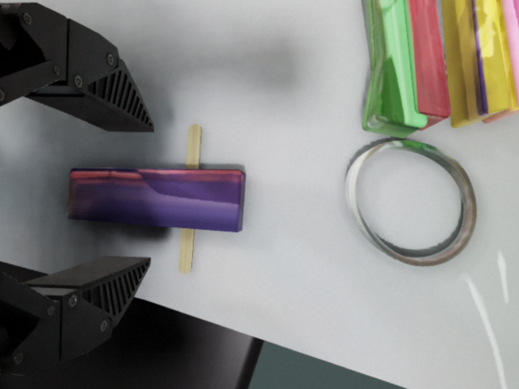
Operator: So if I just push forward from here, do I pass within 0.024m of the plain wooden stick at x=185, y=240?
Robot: No
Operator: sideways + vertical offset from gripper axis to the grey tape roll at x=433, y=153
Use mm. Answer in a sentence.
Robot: The in-plane displacement from the gripper axis to the grey tape roll at x=433, y=153 amounts to 190mm to the right and 28mm up.
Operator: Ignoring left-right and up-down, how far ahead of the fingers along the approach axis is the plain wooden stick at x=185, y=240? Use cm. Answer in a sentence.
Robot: Along the tool axis, the plain wooden stick at x=185, y=240 sits beyond the tool tip by 4.3cm.
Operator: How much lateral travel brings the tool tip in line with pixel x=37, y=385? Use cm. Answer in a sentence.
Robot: The sideways correction needed to align the end effector with pixel x=37, y=385 is 19.2cm to the left.
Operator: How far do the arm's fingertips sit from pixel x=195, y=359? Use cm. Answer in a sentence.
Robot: From the end effector fingertips to pixel x=195, y=359 it is 25.1cm.
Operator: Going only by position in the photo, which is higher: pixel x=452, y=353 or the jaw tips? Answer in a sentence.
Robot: The jaw tips are higher in the photo.
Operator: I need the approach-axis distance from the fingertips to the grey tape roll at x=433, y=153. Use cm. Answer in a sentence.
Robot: The along-axis distance from the fingertips to the grey tape roll at x=433, y=153 works out to 3.2cm.
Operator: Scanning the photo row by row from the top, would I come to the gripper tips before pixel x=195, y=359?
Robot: Yes.
